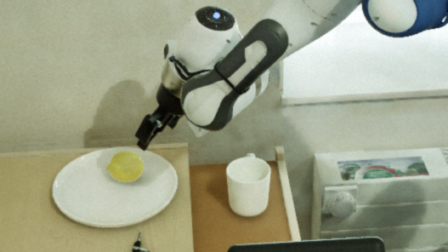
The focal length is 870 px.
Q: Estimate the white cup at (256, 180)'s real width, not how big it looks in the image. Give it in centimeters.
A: 8 cm
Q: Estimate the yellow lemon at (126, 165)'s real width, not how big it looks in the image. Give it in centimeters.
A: 7 cm
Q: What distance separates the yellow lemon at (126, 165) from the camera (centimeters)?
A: 181 cm
